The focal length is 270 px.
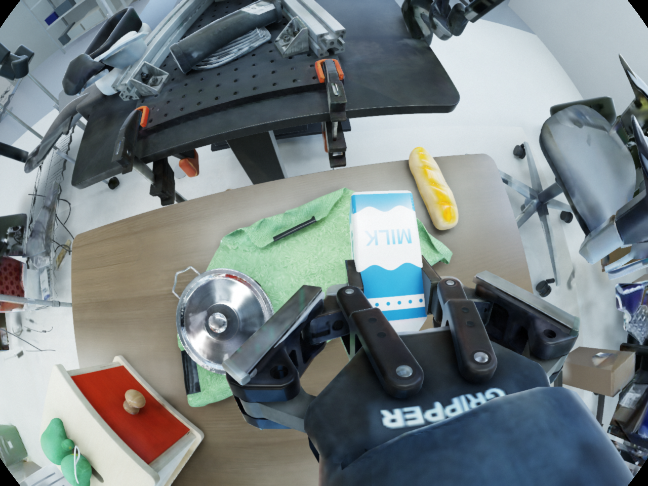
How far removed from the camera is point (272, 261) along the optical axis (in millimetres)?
271

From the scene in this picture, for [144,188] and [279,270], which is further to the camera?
[144,188]

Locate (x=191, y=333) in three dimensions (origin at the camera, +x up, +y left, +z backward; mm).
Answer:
(-85, 125, -222)

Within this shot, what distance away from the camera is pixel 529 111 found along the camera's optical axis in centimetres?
118.7

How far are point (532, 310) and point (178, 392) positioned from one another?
1.080ft

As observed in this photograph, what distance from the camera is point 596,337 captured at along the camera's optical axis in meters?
0.856

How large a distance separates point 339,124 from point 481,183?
19.6cm

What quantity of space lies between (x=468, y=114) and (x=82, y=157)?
1.543 m

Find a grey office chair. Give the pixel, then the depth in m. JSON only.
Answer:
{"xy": [597, 156], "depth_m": 0.502}

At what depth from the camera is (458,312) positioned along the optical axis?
0.090 metres

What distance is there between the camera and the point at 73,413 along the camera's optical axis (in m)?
0.132

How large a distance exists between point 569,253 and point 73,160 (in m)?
2.427

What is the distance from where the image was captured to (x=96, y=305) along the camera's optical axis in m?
0.264

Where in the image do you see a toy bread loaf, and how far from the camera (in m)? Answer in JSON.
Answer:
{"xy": [421, 173], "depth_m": 0.274}

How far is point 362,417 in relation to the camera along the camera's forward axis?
0.061 metres

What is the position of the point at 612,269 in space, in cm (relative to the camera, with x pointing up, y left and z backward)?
(-8.8, -95.2, -51.1)

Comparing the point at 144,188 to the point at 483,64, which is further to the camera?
the point at 483,64

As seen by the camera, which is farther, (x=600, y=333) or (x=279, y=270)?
(x=600, y=333)

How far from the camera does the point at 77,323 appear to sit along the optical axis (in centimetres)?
25.7
